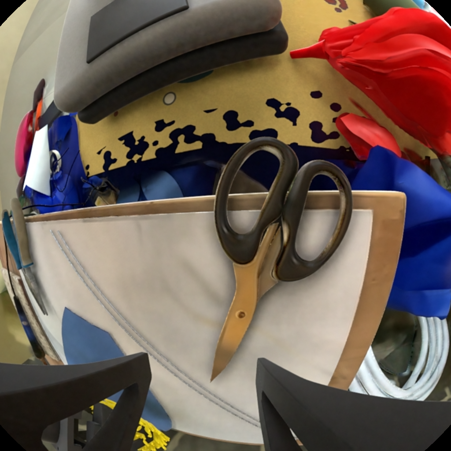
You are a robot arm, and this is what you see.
[INFO] fingertips → the soldering iron at pixel (x=21, y=313): 37.9 centimetres
[INFO] the surface at (x=420, y=198) side-to-side offset relative to the gripper: Right 23.5 centimetres
[INFO] Cam view up-or-down from the tool axis for the surface at (x=349, y=379): Down
[INFO] required lateral move for the surface at (x=349, y=379): Right
[INFO] the surface at (x=420, y=198) depth along approach from fingertips: 8.9 centimetres
[INFO] sideways move to the surface at (x=237, y=352): Right 1.8 centimetres
